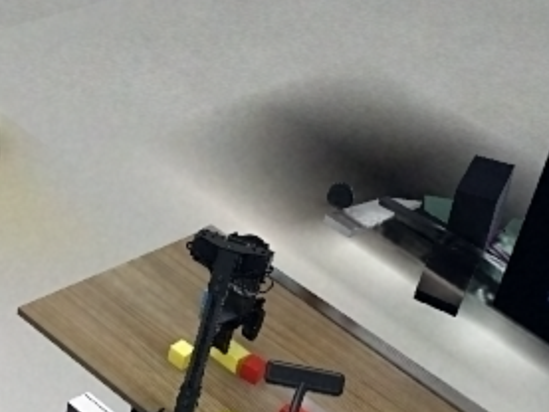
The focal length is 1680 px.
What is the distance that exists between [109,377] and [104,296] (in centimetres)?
19.7

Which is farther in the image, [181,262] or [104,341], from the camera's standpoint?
[181,262]

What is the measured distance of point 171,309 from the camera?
261.2cm

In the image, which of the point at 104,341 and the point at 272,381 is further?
the point at 104,341

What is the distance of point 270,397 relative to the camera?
2.485 metres

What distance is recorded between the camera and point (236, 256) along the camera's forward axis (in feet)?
6.949

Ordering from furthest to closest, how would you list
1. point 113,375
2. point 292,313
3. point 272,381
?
1. point 292,313
2. point 113,375
3. point 272,381

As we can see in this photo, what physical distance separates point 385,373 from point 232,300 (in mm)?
288

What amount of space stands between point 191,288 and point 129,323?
0.151 metres

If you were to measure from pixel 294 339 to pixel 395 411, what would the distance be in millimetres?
203

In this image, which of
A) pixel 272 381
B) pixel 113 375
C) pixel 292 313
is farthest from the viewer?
pixel 292 313

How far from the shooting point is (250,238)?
2347 mm

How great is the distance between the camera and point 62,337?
2.497 m

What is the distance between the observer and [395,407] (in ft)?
8.296

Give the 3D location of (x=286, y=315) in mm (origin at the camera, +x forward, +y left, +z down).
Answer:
(2663, -19, 174)

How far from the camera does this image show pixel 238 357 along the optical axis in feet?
8.208

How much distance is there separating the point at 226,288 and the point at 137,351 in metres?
0.425

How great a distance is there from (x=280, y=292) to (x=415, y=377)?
0.270 meters

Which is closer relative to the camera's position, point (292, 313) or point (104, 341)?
point (104, 341)

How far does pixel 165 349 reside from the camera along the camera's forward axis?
8.287 ft

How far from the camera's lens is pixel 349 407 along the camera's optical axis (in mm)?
2505

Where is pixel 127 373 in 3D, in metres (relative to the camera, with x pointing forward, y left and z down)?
(2.460, 0.215, 0.246)

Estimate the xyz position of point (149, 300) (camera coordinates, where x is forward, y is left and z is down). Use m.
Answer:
(2.621, 0.195, 0.147)
